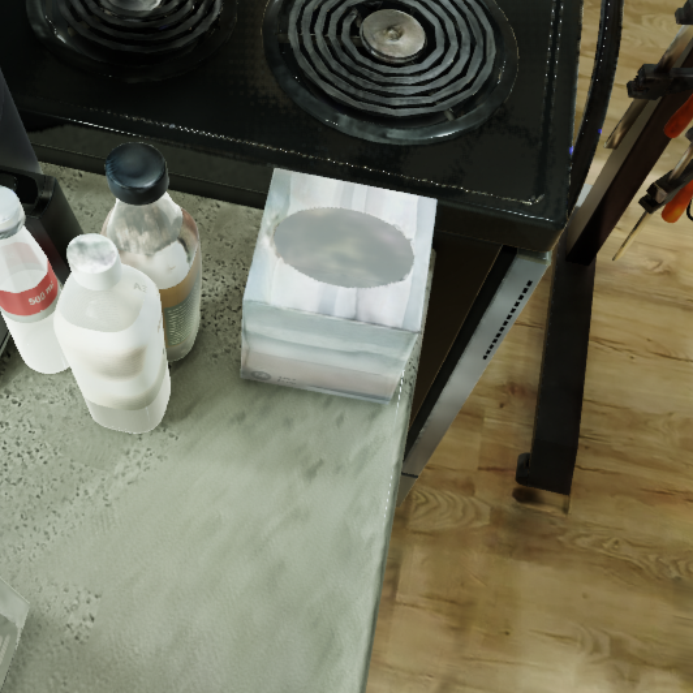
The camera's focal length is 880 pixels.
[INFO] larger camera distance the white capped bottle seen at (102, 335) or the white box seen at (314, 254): The white box
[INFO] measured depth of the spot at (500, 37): 815 mm
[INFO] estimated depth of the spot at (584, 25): 2118 mm
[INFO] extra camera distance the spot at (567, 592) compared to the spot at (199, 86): 764 mm
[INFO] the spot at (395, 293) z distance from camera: 596 mm
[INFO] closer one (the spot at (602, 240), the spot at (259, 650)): The spot at (259, 650)
